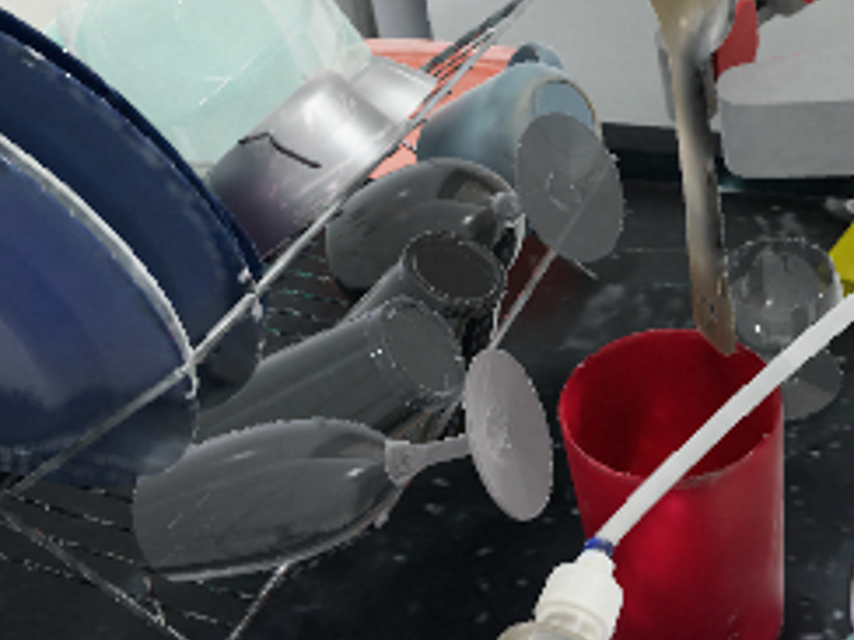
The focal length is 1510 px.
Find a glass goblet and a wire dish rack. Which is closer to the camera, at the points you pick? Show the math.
Glass goblet: pixel (225, 480), depth ≈ 58.5 cm
Wire dish rack: pixel (15, 484), depth ≈ 65.8 cm
Comparison: 58.5 < 65.8
Closer to the camera: glass goblet
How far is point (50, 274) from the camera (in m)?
0.51
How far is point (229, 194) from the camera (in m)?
0.63
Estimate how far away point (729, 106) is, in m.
0.49
